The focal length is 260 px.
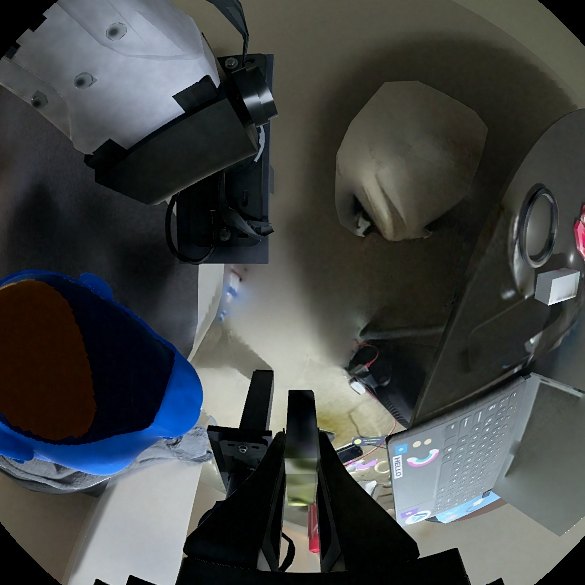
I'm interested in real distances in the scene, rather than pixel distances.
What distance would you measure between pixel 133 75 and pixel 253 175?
17.2 cm

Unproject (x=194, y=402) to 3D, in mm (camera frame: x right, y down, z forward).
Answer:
(-92, 102, 216)

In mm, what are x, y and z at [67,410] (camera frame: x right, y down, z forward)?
(-438, 229, 333)

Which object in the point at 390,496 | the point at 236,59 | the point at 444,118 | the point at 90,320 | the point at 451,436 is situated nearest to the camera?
the point at 236,59

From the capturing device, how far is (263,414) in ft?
1.555

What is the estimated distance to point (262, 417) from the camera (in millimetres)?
466

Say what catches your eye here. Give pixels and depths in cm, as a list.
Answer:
- white rectangular block [547,283]: 17.8 cm
- grey laptop [478,450]: 25.4 cm

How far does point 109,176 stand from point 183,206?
15.7cm

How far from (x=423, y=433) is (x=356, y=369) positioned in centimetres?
37.1

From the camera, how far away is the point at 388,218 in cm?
47.3

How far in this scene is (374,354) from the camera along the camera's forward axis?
597 mm

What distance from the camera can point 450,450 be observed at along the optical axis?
9.83 inches

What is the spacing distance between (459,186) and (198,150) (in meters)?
0.579

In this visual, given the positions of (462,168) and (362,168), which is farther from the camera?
(462,168)

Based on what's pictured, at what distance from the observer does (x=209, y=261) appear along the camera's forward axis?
0.251 m

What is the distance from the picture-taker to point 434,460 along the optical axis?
10.03 inches

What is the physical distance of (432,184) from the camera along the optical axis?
0.451 metres

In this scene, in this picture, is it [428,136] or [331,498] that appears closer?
[331,498]
